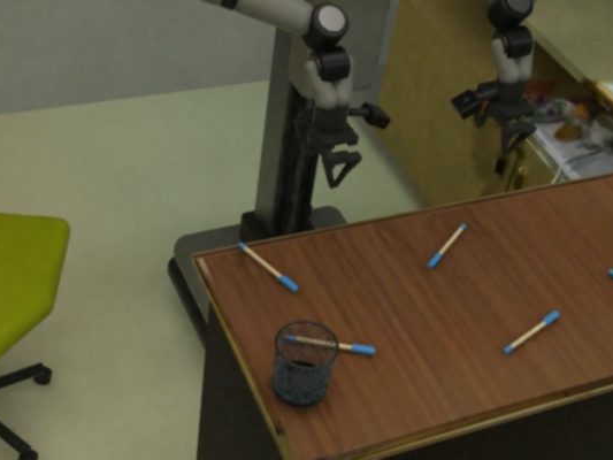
Query: Determine whether the black mesh pen holder at pixel (298, 391) is positioned at a distance of less than 80 centimetres from the camera.
Result: no
Query: What's the camera depth reading for the blue capped pen at pixel (292, 288), in centimeters? Roughly is fine. Spell it out.
Result: one hundred sixty-one centimetres
Query: Looking at this photo, would you say pixel (204, 316) is nearer to the camera than pixel (328, 5)?
Result: no
Query: Does pixel (68, 46) or pixel (216, 346) sit farther from the camera?
Result: pixel (68, 46)
Query: What is the distance between the camera and pixel (291, 55), in centimeters? Roughly is fine. Spell it out.
Result: one hundred ninety-seven centimetres
Query: i need the depth for pixel (29, 449)
I need it in centimeters. Roughly is fine. Spell it out.
Result: two hundred fourteen centimetres
Query: What distance separates pixel (276, 170) from the camera, in centimeters? Roughly is fine. Spell it out.
Result: two hundred twenty-six centimetres
